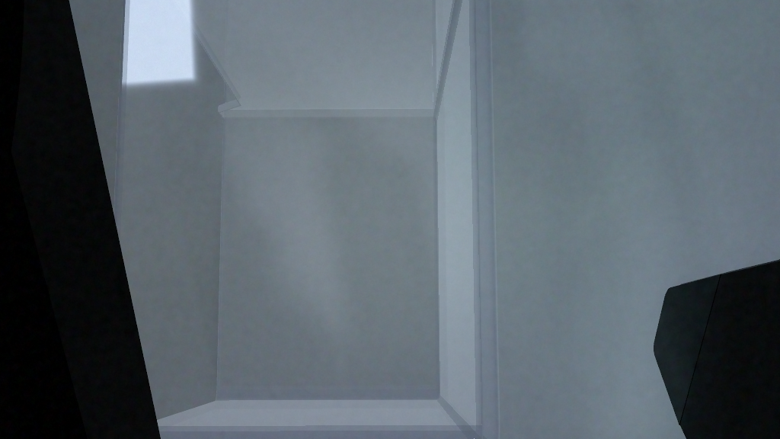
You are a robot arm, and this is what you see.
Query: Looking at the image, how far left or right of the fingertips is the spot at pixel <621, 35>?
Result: 6.1 centimetres right
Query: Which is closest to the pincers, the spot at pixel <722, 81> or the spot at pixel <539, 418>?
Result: the spot at pixel <539, 418>
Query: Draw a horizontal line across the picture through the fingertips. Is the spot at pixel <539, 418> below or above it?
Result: below
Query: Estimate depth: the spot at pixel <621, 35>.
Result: about 21.7 centimetres
